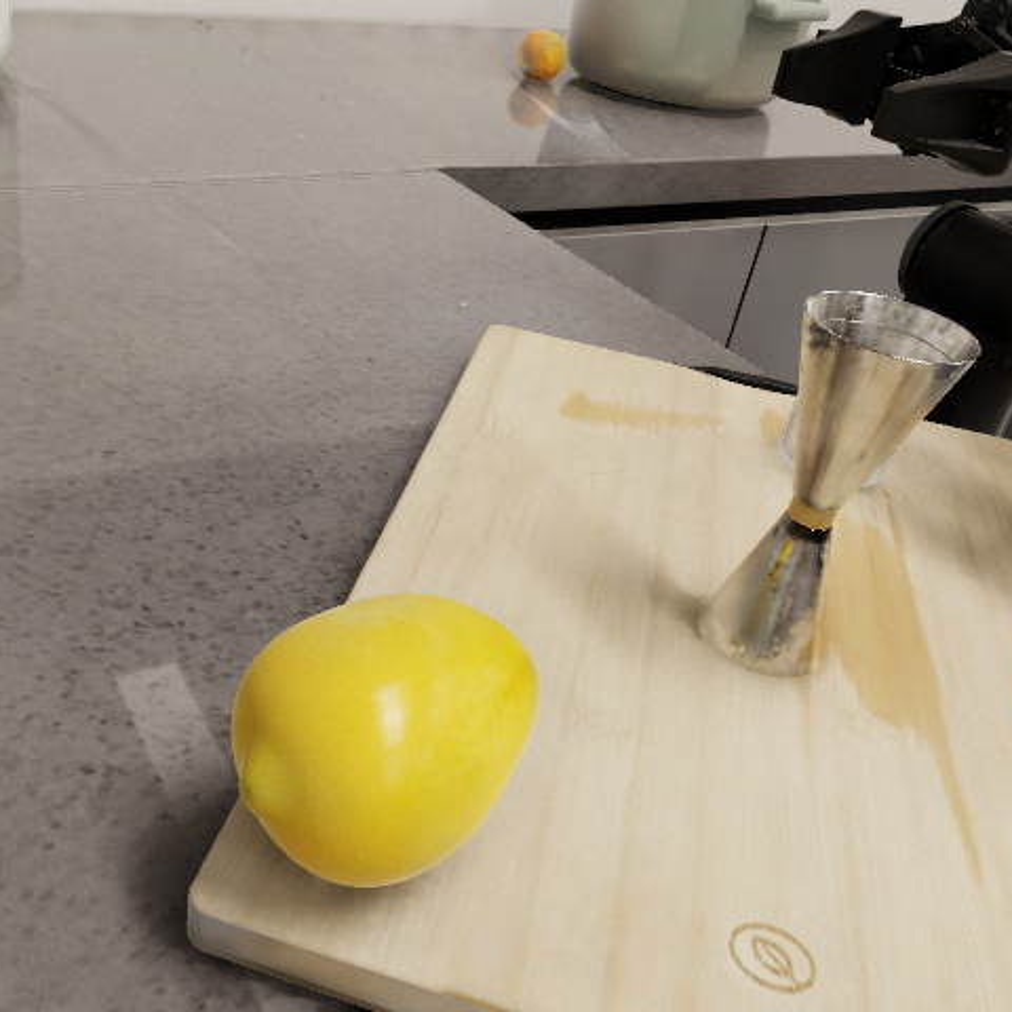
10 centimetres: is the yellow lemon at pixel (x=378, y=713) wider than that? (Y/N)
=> N
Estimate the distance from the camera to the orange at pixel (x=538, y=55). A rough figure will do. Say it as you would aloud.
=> one hundred fourteen centimetres
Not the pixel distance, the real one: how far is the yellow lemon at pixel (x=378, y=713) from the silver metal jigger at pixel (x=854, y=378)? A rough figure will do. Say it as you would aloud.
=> sixteen centimetres
